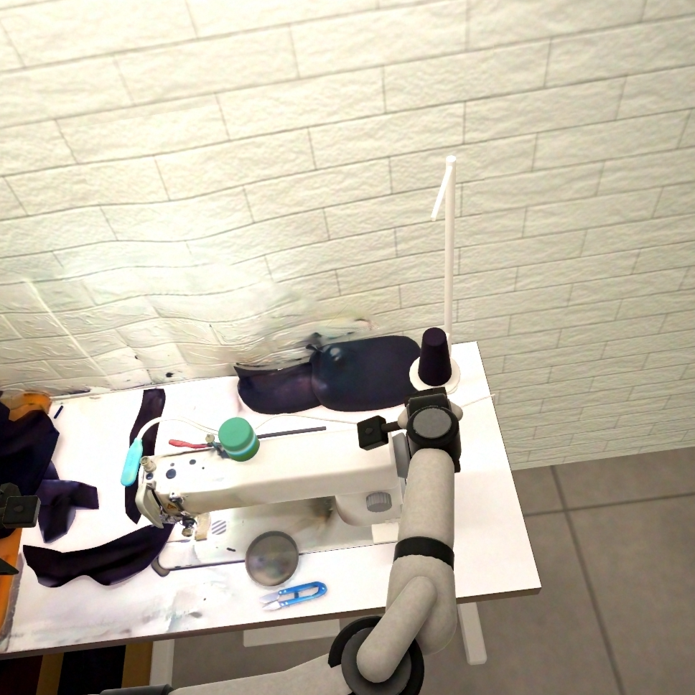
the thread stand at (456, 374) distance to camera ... 1101 millimetres.
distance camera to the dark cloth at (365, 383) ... 1247 millimetres.
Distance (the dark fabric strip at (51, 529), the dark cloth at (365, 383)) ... 674 millimetres.
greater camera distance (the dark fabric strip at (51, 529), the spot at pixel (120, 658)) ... The spot at pixel (120, 658).
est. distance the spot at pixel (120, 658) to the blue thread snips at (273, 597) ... 828 millimetres.
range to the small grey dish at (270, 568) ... 1136 millimetres.
